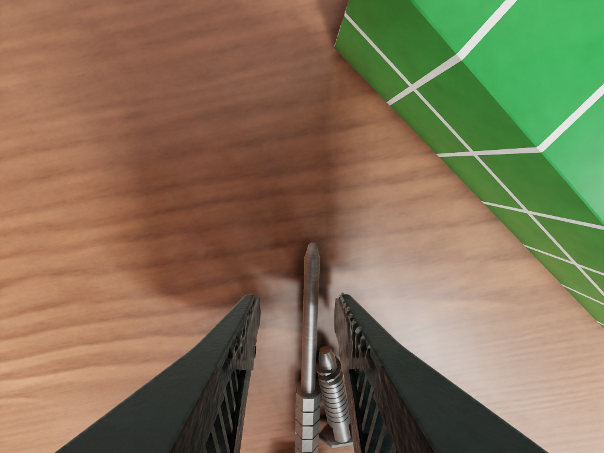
1. Robot, is point (342, 92) under 5.7 cm from your finger tips?
A: Yes
B: No
B
2. In the wrist camera, up or down from the end effector centerline, how far is point (399, 65)?
A: 7.6 cm up
B: 7.6 cm down
A
3. In this wrist-cam shot, is point (112, 364) right of the fingers?
A: No
B: Yes
A
4. Along the gripper frame's vertical axis, how far is point (112, 364) from where the gripper points?
A: 3.7 cm up
B: 3.7 cm down
B
5. Given the gripper's current pointing direction, how far ahead of the fingertips is point (112, 364)? I need it in centimeters.
0.5 cm
6. In the direction the gripper is pointing, how far off is point (399, 65)? I need it in centimeters.
0.7 cm
